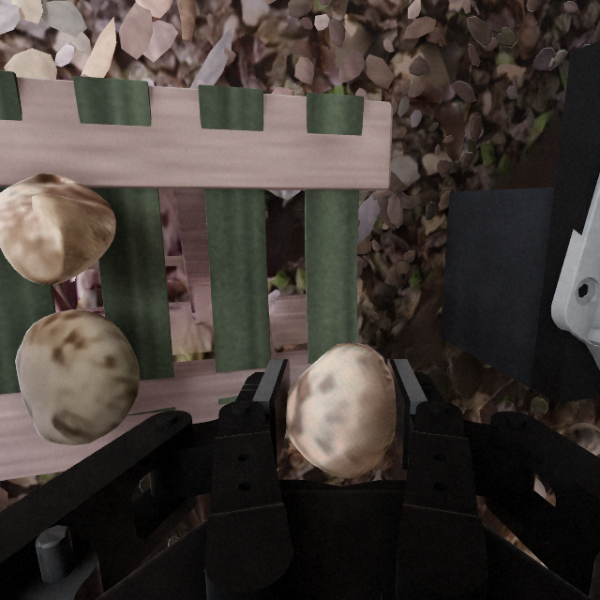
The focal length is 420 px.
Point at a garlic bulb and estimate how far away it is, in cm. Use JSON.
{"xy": [340, 435], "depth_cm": 12.7}
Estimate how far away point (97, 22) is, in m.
0.295
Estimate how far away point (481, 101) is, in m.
0.385
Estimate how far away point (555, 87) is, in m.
0.400
